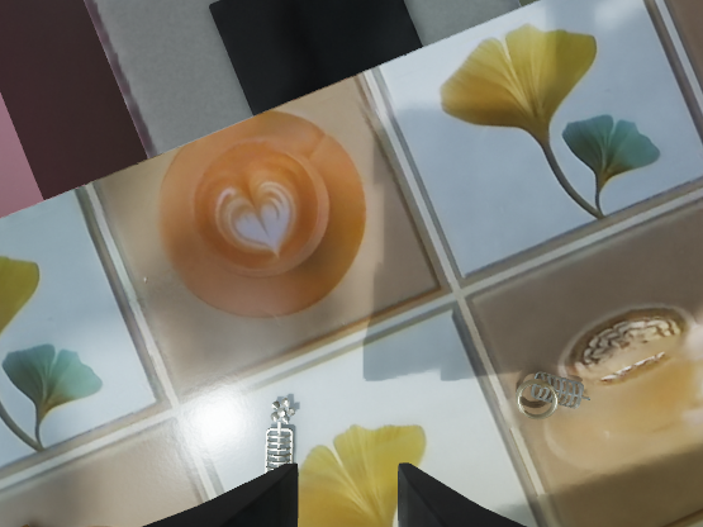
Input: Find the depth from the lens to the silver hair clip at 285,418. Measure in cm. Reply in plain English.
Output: The silver hair clip at 285,418 is at a depth of 11.3 cm.
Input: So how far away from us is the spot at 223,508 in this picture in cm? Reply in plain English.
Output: The distance between the lens and the spot at 223,508 is 4.5 cm.
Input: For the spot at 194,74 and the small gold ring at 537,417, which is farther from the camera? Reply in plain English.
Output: Depth comparison of the spot at 194,74 and the small gold ring at 537,417: the farther is the spot at 194,74.
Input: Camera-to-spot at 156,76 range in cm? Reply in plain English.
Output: The depth of the spot at 156,76 is 38.0 cm.
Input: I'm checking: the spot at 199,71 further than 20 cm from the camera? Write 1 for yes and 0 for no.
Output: 1
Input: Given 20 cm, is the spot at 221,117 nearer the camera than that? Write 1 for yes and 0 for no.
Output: 0
